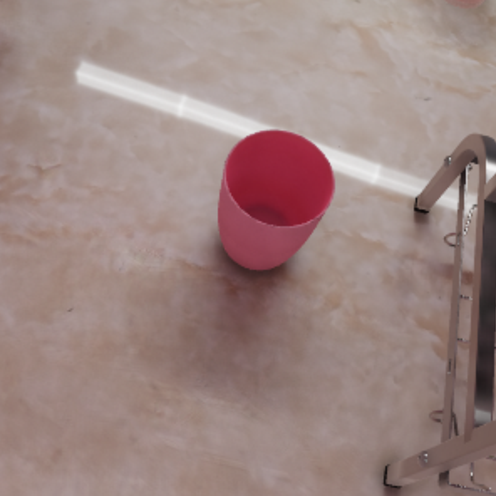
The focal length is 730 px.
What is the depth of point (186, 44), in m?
0.670
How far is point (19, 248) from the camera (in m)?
0.546
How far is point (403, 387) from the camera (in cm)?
55.9
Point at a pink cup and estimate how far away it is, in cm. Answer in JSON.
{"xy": [257, 193], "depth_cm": 59.1}
